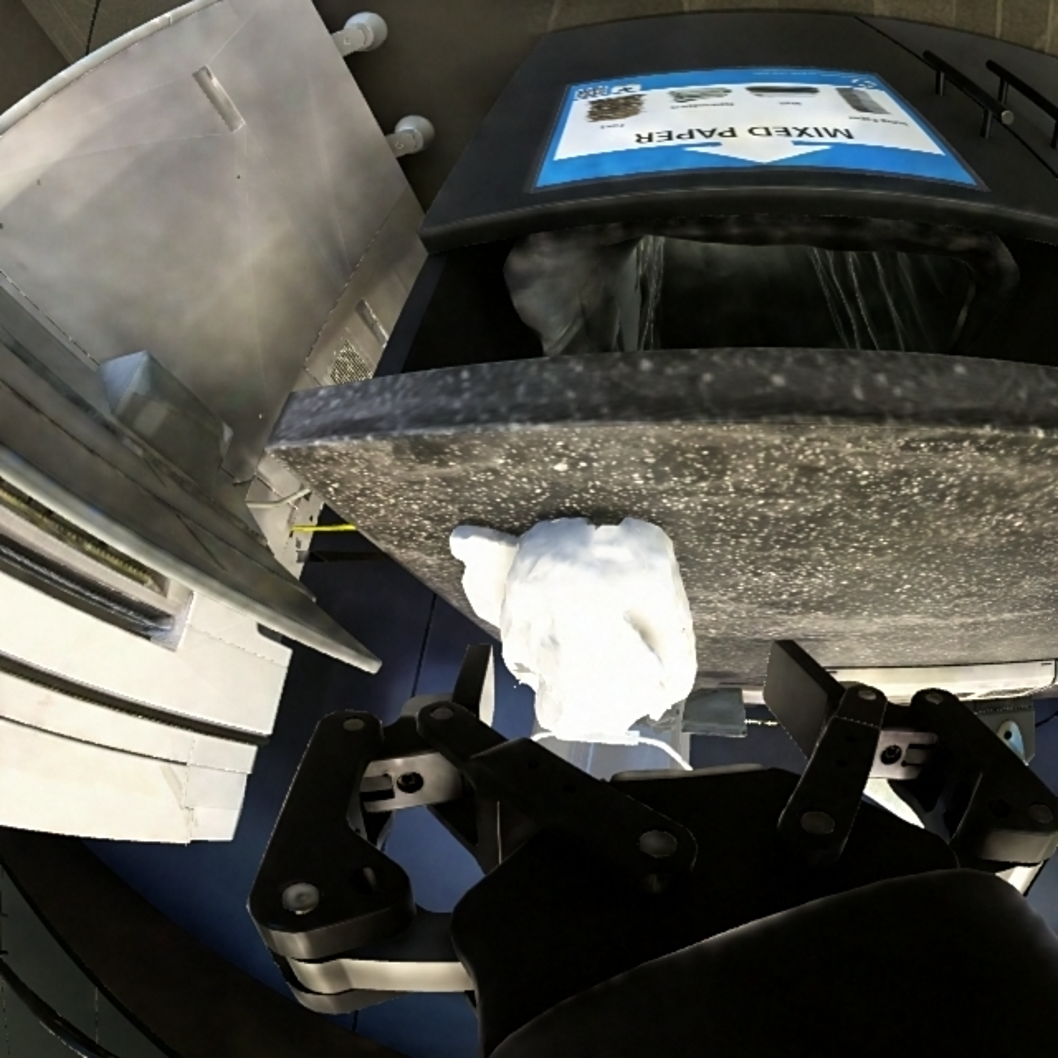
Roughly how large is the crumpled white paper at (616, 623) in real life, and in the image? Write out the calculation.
Real span ~ 9.0 cm
Edge pixels: (501, 633), (692, 618)
Apparent span = sqrt((692 - 501)**2 + (633 - 618)**2) = 192 px
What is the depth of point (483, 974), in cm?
5.0
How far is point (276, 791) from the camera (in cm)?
81.1
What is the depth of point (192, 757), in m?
0.485
